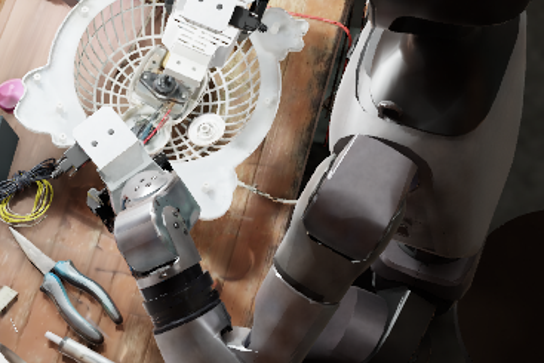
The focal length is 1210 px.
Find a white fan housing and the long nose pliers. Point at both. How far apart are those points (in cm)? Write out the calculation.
White fan housing: at (34, 110), depth ≈ 131.2 cm
Long nose pliers: at (51, 289), depth ≈ 132.9 cm
Offset across the image ≈ 19.7 cm
Depth offset = 132.9 − 131.2 = 1.7 cm
Straight-line distance = √(offset across the image² + depth offset²) = √(19.7² + 1.7²) = 19.8 cm
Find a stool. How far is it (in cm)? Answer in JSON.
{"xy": [534, 301], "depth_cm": 159.4}
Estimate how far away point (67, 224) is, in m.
1.379
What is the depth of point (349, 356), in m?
1.311
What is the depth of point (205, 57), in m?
1.264
